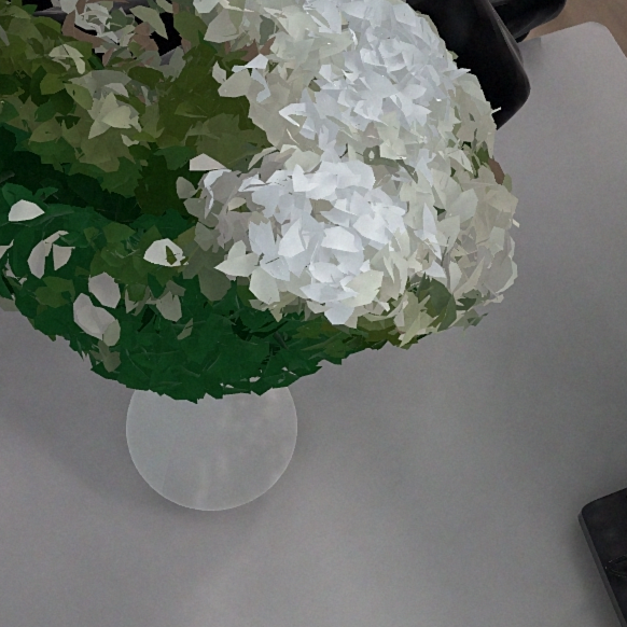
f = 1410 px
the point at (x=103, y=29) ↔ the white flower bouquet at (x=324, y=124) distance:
189mm
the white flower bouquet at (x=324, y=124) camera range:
628mm
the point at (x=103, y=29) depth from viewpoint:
759mm
